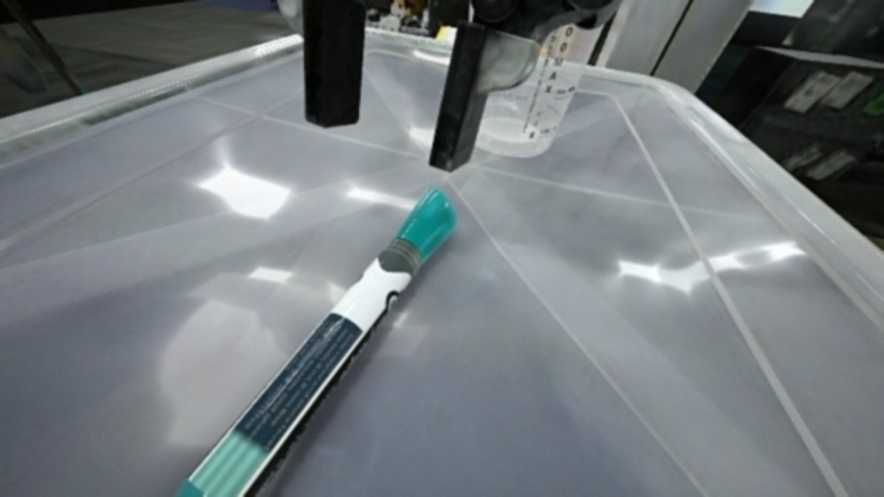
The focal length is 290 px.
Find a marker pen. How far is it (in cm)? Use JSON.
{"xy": [354, 323], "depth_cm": 9.0}
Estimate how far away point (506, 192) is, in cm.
17.5
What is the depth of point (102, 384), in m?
0.084
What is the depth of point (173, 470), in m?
0.074
